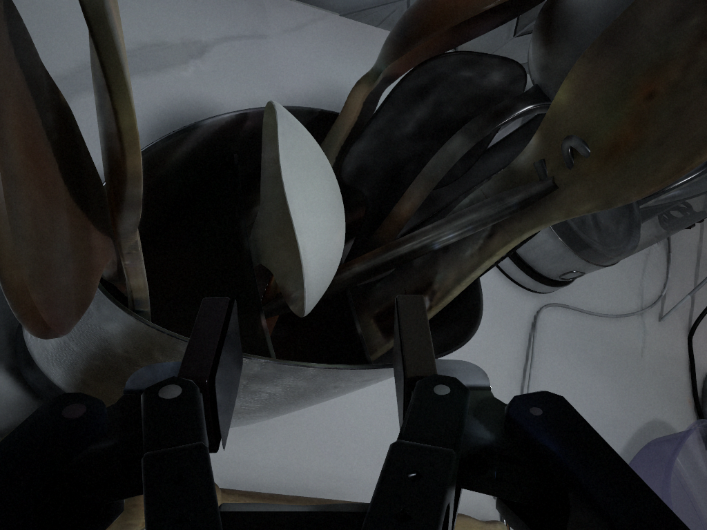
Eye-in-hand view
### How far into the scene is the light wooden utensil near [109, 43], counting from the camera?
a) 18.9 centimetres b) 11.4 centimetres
b

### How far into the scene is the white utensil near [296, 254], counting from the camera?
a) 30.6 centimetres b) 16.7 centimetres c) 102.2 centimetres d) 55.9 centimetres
a

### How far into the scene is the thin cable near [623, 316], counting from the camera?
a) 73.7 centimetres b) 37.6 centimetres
a

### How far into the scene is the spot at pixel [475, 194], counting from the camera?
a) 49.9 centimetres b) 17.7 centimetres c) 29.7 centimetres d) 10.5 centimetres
c

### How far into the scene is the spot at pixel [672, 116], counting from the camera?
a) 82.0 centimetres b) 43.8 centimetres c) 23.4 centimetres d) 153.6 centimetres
c

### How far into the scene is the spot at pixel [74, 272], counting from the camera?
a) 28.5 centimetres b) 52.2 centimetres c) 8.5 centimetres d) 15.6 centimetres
d

